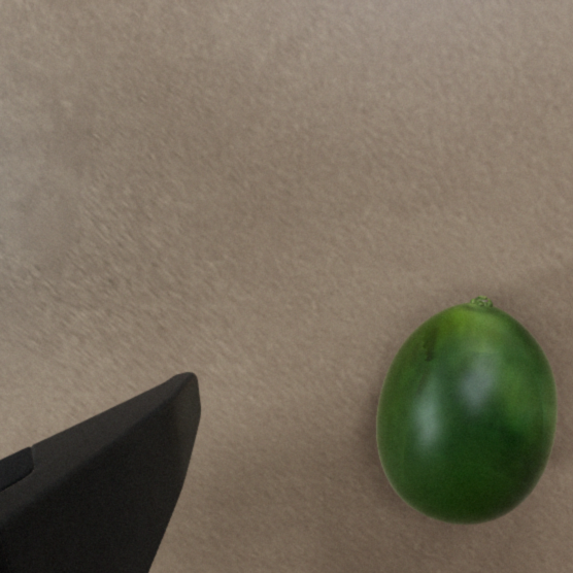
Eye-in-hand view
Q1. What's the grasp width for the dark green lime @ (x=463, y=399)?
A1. Just about 5.9 centimetres.

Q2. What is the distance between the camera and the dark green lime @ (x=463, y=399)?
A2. 18.0 centimetres, roughly.

